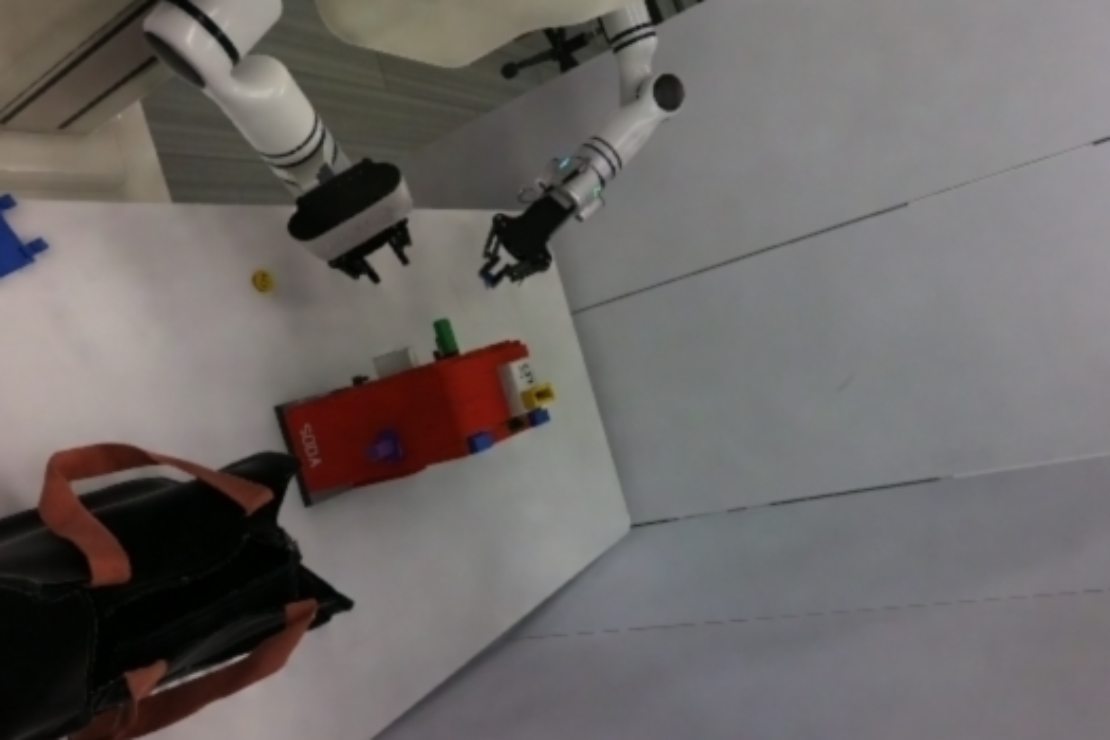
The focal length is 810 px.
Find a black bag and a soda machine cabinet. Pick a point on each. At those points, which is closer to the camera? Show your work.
Black bag: pixel (111, 599), depth ≈ 49.4 cm
Soda machine cabinet: pixel (330, 470), depth ≈ 83.4 cm
Depths: 49.4 < 83.4
Closer: black bag
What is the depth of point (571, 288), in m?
1.459
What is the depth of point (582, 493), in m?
1.343
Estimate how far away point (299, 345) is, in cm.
90.8
